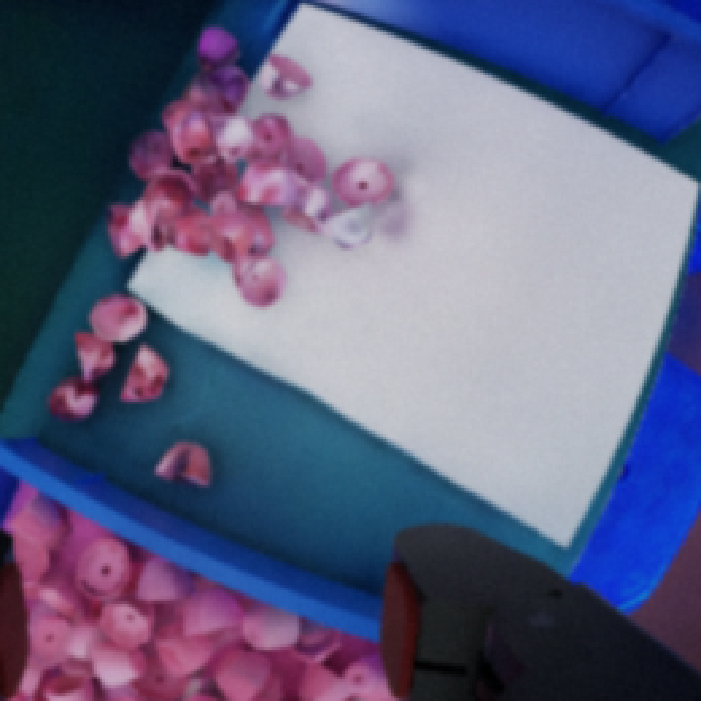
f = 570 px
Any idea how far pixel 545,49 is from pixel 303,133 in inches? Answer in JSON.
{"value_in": 7.1}
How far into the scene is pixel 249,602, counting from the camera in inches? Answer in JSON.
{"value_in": 12.1}
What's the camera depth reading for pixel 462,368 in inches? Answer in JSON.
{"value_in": 14.1}
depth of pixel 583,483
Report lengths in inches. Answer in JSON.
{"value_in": 14.0}
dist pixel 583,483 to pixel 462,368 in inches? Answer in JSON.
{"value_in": 4.6}
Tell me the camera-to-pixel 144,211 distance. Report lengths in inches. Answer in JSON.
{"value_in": 12.5}
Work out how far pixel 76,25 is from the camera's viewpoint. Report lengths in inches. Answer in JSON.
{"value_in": 15.5}
